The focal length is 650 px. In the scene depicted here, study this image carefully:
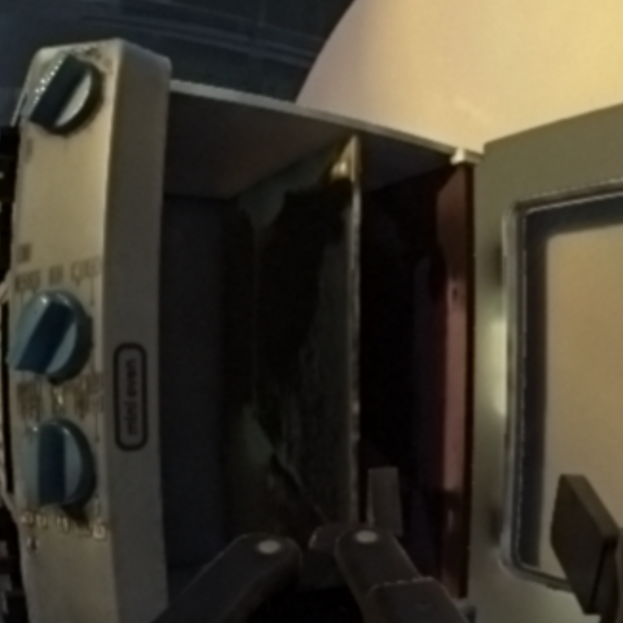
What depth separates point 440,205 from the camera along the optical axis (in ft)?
1.673

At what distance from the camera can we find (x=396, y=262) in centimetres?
55.4

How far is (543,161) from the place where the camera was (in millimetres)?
418

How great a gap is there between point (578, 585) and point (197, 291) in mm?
505

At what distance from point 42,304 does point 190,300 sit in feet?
1.067

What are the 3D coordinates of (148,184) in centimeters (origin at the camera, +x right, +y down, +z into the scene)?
(-7.8, -6.3, 30.5)

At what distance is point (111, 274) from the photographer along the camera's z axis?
0.292 m

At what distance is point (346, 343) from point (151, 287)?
166 millimetres

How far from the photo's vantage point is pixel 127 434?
0.289m

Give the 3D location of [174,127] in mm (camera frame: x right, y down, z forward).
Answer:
(-93, -128, 428)

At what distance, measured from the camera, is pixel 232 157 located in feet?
1.637

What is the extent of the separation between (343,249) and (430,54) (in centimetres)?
28.8

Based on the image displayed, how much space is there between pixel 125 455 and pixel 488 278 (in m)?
0.287

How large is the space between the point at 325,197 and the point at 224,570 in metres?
0.383

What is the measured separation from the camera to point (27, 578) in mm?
293

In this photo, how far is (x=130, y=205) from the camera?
299 mm

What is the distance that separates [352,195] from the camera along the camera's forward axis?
0.438 metres

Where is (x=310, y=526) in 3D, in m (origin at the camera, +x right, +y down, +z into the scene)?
(-0.002, 0.158, 0.461)
